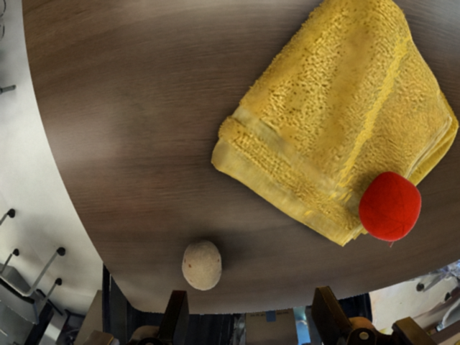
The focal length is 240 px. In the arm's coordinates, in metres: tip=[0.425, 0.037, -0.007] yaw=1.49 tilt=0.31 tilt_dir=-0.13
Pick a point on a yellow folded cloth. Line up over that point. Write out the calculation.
Yellow folded cloth: at (326, 131)
Spot straight below the gripper: (245, 206)
Gap right in the picture ≈ 0.055 m
Gap up in the picture ≈ 0.075 m
Picture right, in the arm's axes = (cos(yaw), sin(yaw)) = (cos(1.49), sin(1.49)) = (0.081, 0.997)
Picture up, in the arm's axes = (-sin(yaw), cos(yaw)) = (-0.997, 0.081)
Move = gap right × picture right + gap up × picture up = 0.055 × (0.081, 0.997) + 0.075 × (-0.997, 0.081) = (-0.070, 0.061) m
New position = tip + move = (0.425, 0.037) + (-0.070, 0.061) = (0.355, 0.098) m
Distance to move = √((-0.070)² + 0.061²) = 0.093 m
Lined up to begin with (within 0.02 m)? 0.093 ≥ 0.02, so no
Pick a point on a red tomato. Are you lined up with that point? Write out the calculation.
Red tomato: at (398, 201)
Spot straight below the gripper: (245, 206)
Gap right in the picture ≈ 0.106 m
Gap up in the picture ≈ 0.039 m
Picture right, in the arm's axes = (cos(yaw), sin(yaw)) = (cos(1.49), sin(1.49)) = (0.081, 0.997)
Picture up, in the arm's axes = (-sin(yaw), cos(yaw)) = (-0.997, 0.081)
Move = gap right × picture right + gap up × picture up = 0.106 × (0.081, 0.997) + 0.039 × (-0.997, 0.081) = (-0.030, 0.109) m
New position = tip + move = (0.425, 0.037) + (-0.030, 0.109) = (0.395, 0.146) m
Distance to move = √((-0.030)² + 0.109²) = 0.113 m
Lined up (within 0.02 m)? 0.113 ≥ 0.02, so no
